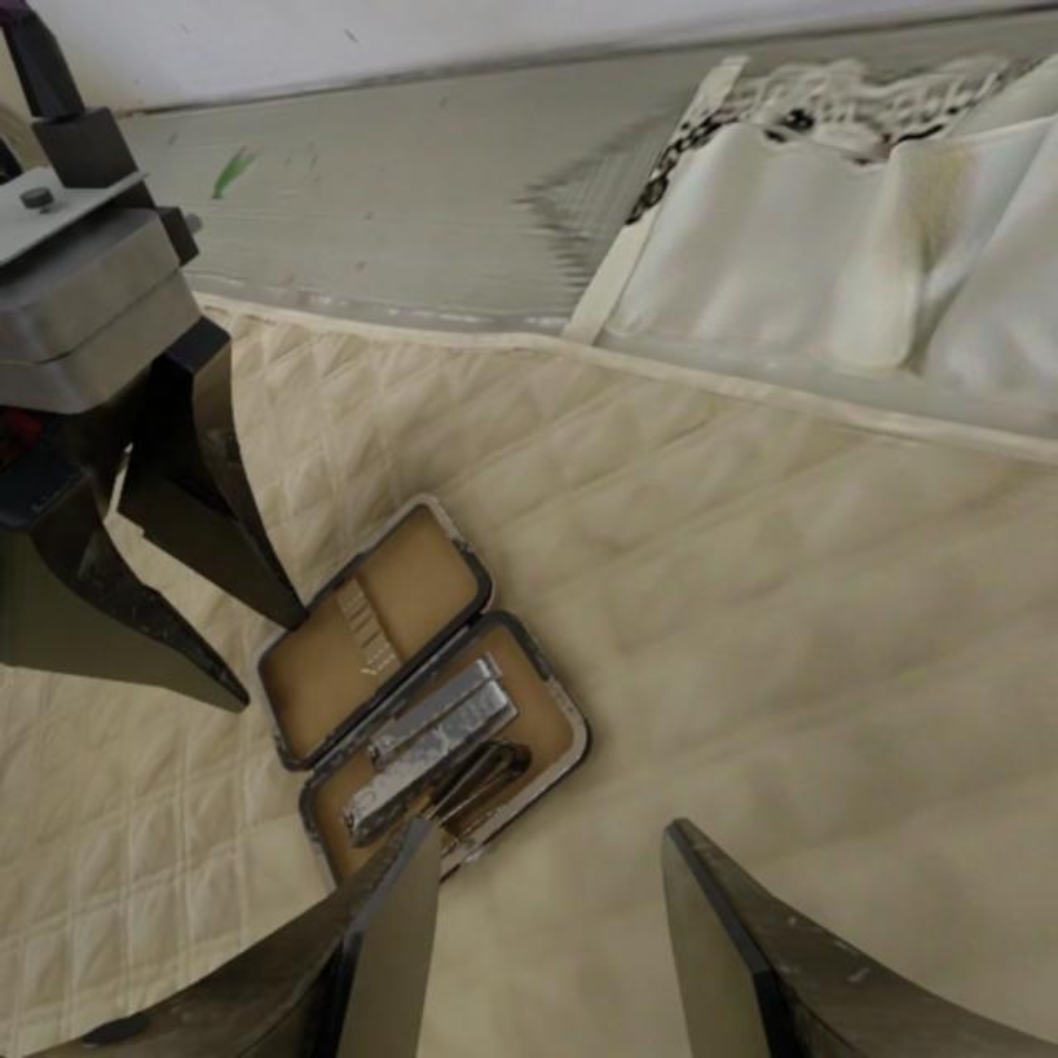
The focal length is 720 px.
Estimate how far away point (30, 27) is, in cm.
13.5
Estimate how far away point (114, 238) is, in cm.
14.1
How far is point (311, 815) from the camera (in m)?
0.254
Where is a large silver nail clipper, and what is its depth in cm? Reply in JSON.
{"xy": [432, 756], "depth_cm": 23.4}
